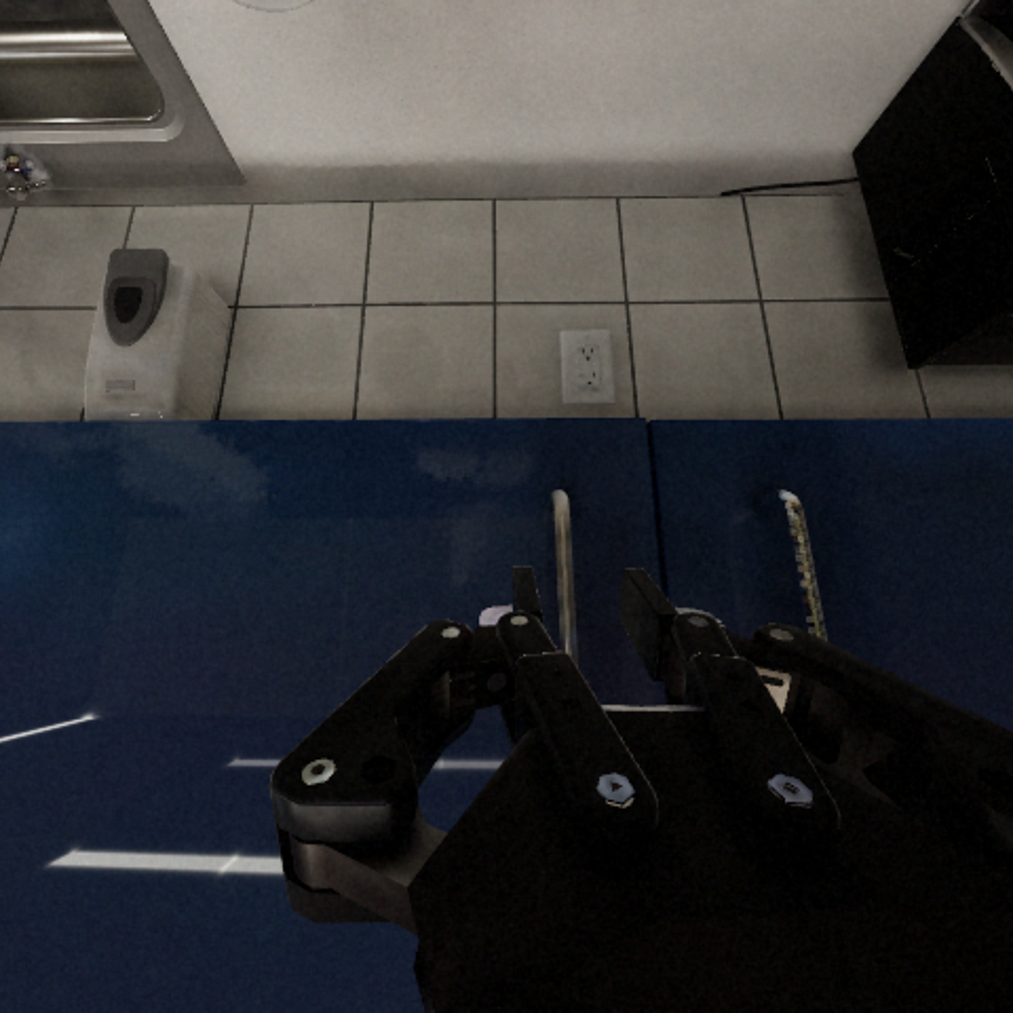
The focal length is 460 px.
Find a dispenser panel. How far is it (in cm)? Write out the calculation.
Location: (123, 294)
Endpoints: (103, 297), (164, 297)
Apparent size = 164 - 103 = 61 px
True size ≈ 7.5 cm
Distance = focal length · true size / apparent size = 460 · 7.5 / 61 = 56.6 cm
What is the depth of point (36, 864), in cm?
20.2
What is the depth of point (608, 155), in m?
0.679
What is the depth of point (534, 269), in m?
0.711
